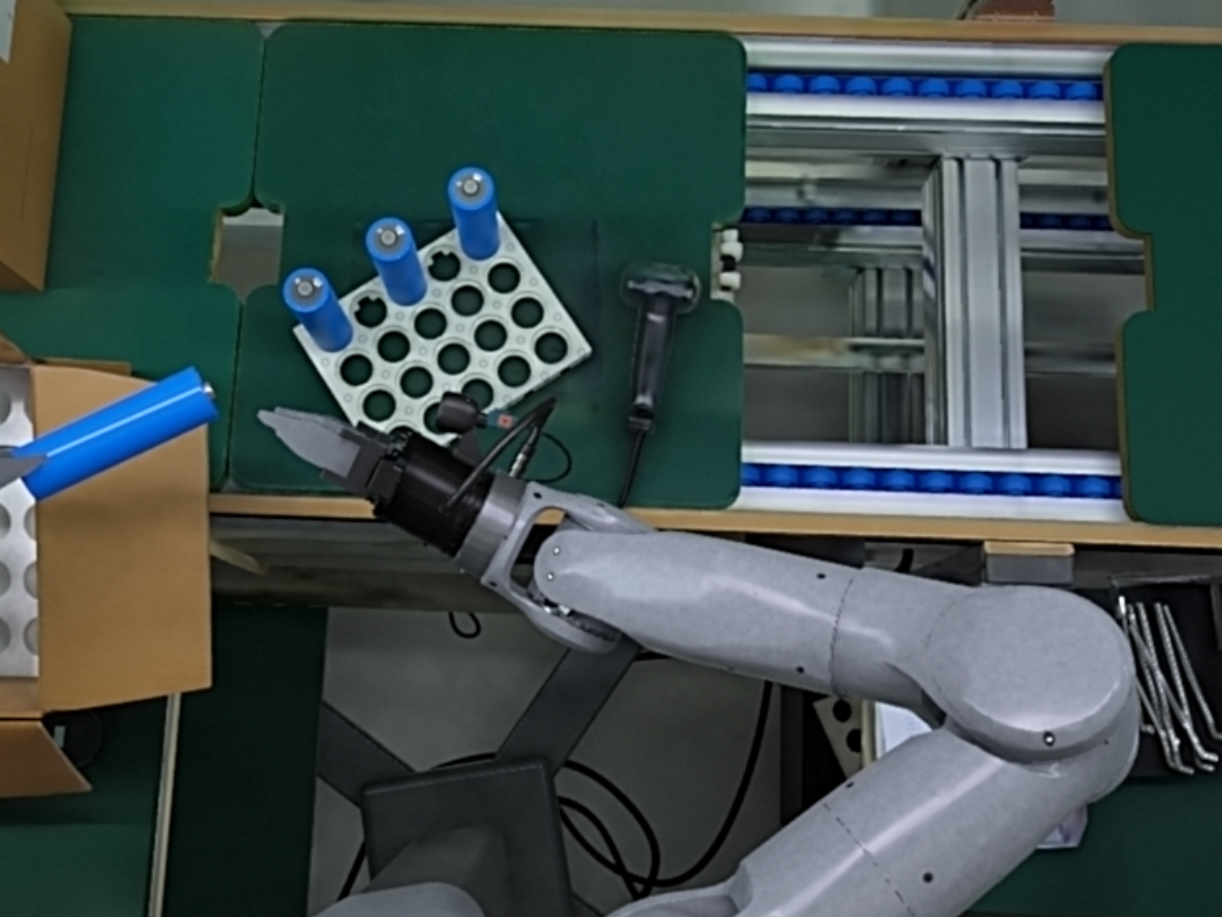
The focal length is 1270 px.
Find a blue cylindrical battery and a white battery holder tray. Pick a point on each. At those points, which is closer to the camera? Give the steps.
Blue cylindrical battery: pixel (143, 416), depth ≈ 87.3 cm
White battery holder tray: pixel (390, 383), depth ≈ 122.3 cm
Compare the depths: 87.3 < 122.3
Answer: blue cylindrical battery
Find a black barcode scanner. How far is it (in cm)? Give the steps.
Pixel: (670, 287)
Edges: (636, 430), (664, 264)
Size in pixels = √((664 - 636)² + (430 - 264)²) = 168 px
Actual size ≈ 15.6 cm
Distance from the camera = focal length · actual size / size in pixels = 1270 · 15.6 / 168 = 117.9 cm
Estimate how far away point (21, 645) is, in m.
1.132
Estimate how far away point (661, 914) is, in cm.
74.0
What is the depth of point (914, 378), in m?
1.717
